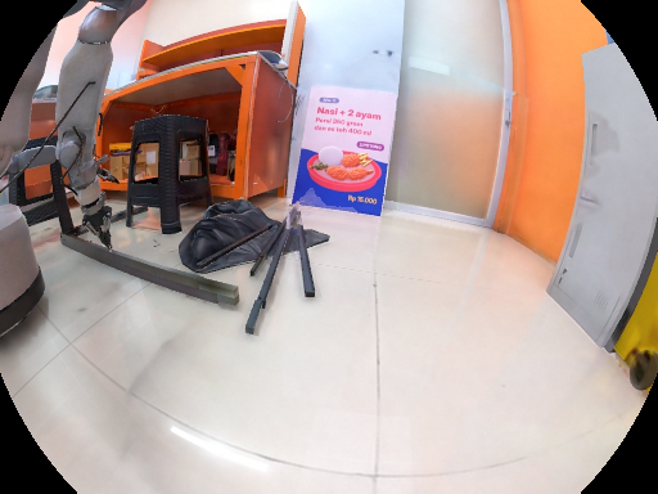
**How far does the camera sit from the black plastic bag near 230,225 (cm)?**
86.0 cm

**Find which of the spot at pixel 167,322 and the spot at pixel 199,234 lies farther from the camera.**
the spot at pixel 199,234

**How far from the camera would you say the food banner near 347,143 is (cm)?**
153.8 cm

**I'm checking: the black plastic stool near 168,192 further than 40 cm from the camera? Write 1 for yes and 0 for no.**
1

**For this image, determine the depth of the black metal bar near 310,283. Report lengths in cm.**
61.9 cm

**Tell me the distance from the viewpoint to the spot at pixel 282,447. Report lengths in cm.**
23.8 cm

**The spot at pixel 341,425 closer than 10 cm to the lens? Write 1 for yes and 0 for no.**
0

